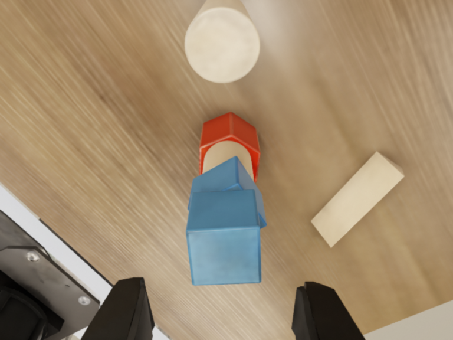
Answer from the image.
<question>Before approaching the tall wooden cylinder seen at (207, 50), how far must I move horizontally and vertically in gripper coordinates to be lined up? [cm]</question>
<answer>Aligning the claw with the tall wooden cylinder seen at (207, 50) in gripper coordinates takes 0.6 centimeters to the left and 7.6 centimeters up.</answer>
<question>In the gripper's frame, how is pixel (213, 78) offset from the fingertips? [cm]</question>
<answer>Measured from the fingertips in the end effector's frame, pixel (213, 78) lies 0.4 centimeters to the left, 6.5 centimeters up and 5.6 centimeters forward.</answer>
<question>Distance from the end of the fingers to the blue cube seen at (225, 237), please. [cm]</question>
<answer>I estimate 2.2 centimeters.</answer>
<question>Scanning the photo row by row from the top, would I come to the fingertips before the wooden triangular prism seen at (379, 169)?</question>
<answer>No.</answer>
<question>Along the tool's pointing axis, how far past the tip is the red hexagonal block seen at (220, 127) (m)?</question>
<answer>Around 0.123 meters to go.</answer>
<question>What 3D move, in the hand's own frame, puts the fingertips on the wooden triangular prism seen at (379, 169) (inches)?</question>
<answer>In the end effector's own frame, reaching the wooden triangular prism seen at (379, 169) takes a move of 4.4 inches to the right, 1.0 inches down and 5.3 inches forward.</answer>
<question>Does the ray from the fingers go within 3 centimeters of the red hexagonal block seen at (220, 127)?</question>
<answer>Yes.</answer>
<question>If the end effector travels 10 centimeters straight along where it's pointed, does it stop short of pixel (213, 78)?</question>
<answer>No.</answer>
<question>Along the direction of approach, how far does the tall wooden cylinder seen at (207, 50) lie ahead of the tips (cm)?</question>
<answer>The tall wooden cylinder seen at (207, 50): 5.6 centimeters.</answer>
